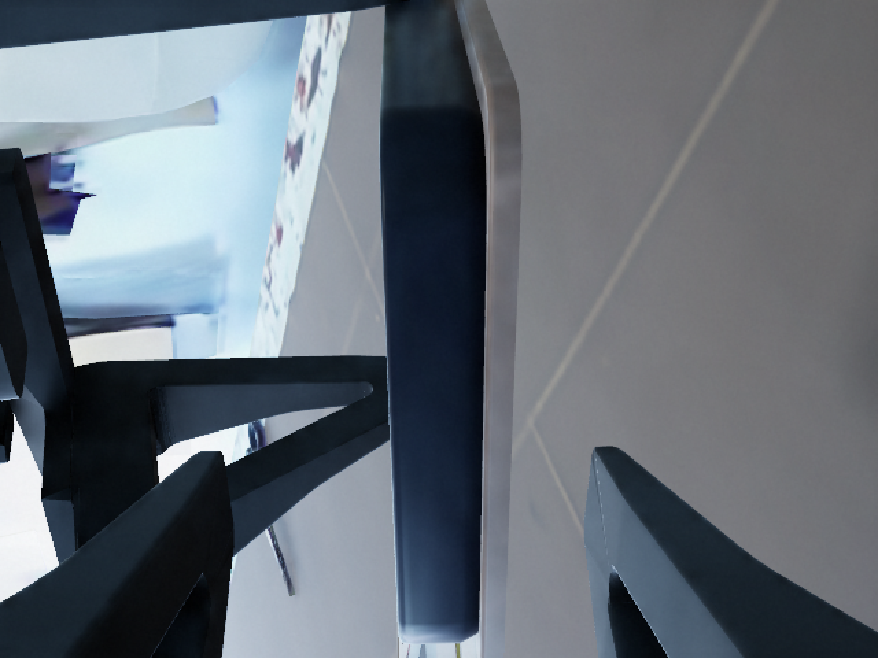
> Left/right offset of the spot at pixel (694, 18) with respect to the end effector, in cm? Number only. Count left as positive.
-13
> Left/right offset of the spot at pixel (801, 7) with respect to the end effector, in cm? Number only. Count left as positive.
-15
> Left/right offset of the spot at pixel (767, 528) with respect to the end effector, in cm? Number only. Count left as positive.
-15
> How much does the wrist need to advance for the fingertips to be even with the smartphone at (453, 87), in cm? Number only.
2
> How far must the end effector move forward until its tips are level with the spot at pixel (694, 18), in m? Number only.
0.34
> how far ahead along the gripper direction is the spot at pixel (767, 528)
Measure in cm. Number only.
22
